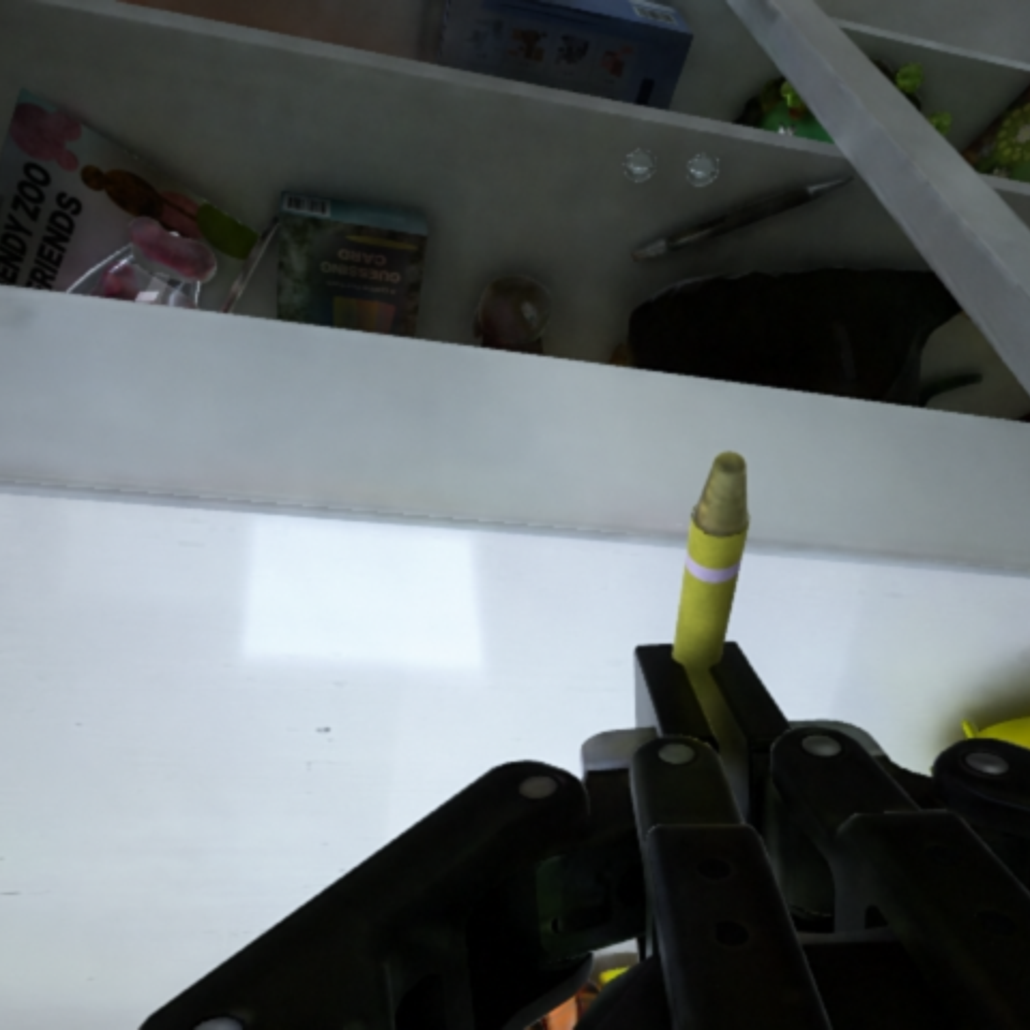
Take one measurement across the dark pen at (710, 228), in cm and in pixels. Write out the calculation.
Physical size: about 14.0 cm
Edge pixels: (630, 258), (851, 176)
Size in pixels = sqrt((851 - 630)^2 + (258 - 176)^2) = 236 px
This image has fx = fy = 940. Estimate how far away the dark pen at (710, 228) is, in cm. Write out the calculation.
Depth = focal length * physical size / size in pixels = 940 * 14.0 / 236 = 55.8 cm
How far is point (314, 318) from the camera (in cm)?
57.5
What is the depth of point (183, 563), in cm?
19.3
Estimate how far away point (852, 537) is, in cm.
21.9
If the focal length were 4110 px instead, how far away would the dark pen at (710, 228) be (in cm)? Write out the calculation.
Depth = focal length * physical size / size in pixels = 4110 * 14.0 / 236 = 243.8 cm
